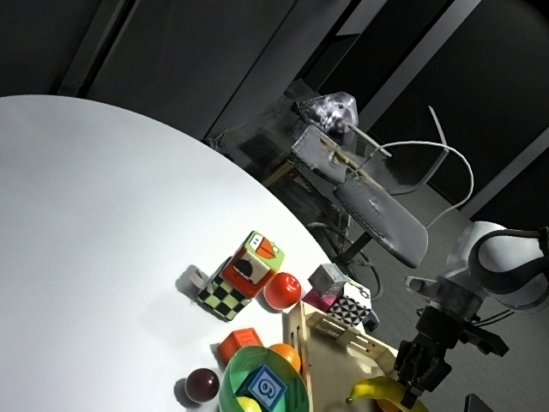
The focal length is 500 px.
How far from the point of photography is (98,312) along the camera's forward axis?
31.19 inches

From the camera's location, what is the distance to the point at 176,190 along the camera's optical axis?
3.844 feet

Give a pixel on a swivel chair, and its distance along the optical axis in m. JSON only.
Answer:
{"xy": [412, 246], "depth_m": 2.225}

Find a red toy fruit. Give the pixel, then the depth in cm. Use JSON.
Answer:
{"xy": [284, 297], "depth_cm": 102.9}

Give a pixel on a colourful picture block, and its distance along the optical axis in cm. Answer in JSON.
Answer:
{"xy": [243, 265], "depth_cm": 88.9}

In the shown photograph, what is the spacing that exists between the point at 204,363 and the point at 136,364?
12.5 cm

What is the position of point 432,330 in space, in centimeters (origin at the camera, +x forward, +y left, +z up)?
(87.1, -27.4, -21.5)

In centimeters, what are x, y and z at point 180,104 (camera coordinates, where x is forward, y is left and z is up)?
(211.9, 39.6, 42.9)

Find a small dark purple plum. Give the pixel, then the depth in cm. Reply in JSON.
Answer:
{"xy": [198, 380], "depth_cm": 75.6}

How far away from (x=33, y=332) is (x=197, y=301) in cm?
31.0

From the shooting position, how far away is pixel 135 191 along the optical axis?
1076mm

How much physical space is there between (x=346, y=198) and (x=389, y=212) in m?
0.280

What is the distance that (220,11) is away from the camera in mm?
1755

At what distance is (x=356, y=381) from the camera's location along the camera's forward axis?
1.053 metres

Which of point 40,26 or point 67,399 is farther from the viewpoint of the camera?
point 40,26

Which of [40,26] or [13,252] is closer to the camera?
[13,252]

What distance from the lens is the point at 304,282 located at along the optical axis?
121.8 cm

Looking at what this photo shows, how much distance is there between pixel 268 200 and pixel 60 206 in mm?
628

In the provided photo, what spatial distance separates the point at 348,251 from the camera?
2496 mm

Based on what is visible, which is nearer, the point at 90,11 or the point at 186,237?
the point at 186,237

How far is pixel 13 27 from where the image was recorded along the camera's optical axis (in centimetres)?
100.9

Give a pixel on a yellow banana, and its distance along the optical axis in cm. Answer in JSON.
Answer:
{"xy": [389, 390], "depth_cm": 86.1}
